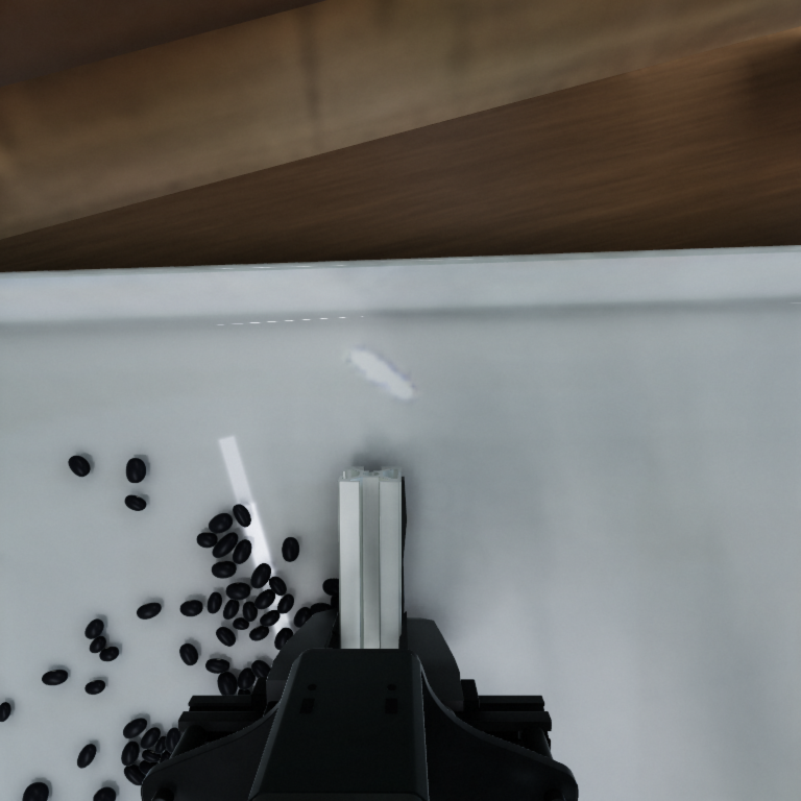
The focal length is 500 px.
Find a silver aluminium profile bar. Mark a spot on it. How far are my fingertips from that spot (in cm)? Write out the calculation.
Where the fingertips would meet: at (373, 644), depth: about 17.8 cm
Silver aluminium profile bar: at (362, 572), depth: about 16.5 cm
Ahead = object depth - fingertip depth = 16.5 - 17.8 = -1.3 cm
Right of the fingertips: about -0.3 cm
Down from the fingertips: about -3.0 cm
Straight-line distance = sqrt(ahead^2 + right^2 + down^2) = sqrt((-1.3)^2 + (-0.3)^2 + (-3.0)^2) = 3.3 cm
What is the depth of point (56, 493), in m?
0.183
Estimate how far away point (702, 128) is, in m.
0.171
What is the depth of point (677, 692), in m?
0.189
